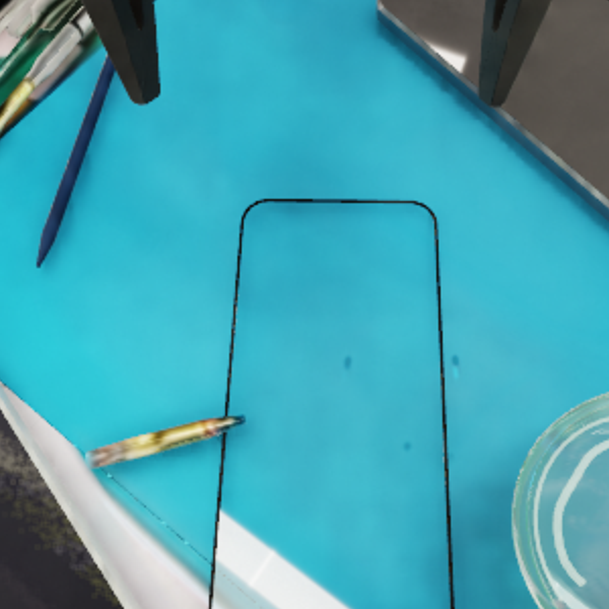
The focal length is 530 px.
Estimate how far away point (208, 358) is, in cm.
17.9
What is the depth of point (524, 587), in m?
0.16
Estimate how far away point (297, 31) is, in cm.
22.3
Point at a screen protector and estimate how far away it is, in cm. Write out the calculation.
Location: (333, 360)
Edge pixels: (241, 425), (446, 425)
Span in the image = 446 - 241 = 205 px
Actual span: about 6.6 cm
Depth = focal length * actual span / span in the image = 530 * 6.6 / 205 = 17.1 cm
